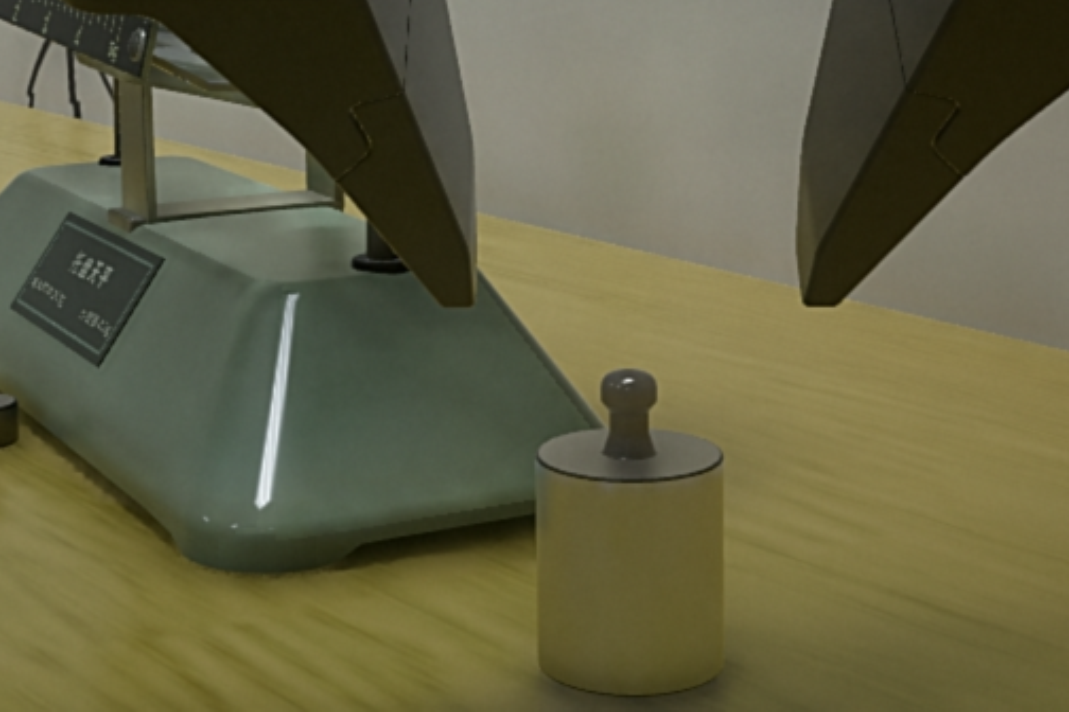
[request] Please work out how wide the large silver weight at <607, 581> is. Measure in cm. Reply in plain English.
[reply] To grasp the large silver weight at <607, 581>, the gripper must open about 2.3cm.
[request] What's your best estimate of how long the large silver weight at <607, 581> is in cm? Reply in plain English.
[reply] The span of the large silver weight at <607, 581> along its longest direction is 3.9cm.
